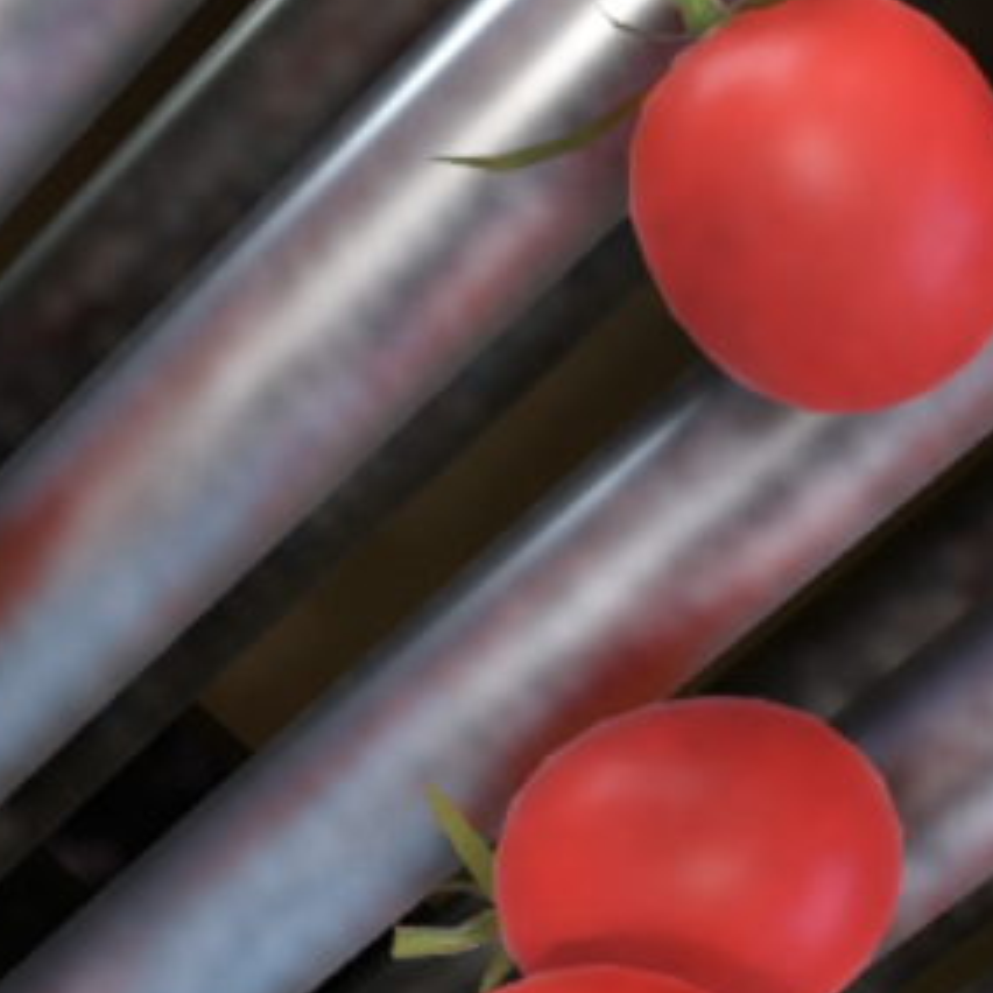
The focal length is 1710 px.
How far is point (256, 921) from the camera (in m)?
0.14
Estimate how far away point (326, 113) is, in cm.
17.9
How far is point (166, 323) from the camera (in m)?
0.13
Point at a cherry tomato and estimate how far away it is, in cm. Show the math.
Location: (833, 131)
Edge pixels: (668, 309), (892, 0)
Size in pixels = sqrt((892 - 668)^2 + (309 - 0)^2) = 382 px
Physical size ≈ 2.3 cm
Distance = focal length * physical size / size in pixels = 1710 * 2.3 / 382 = 10.3 cm
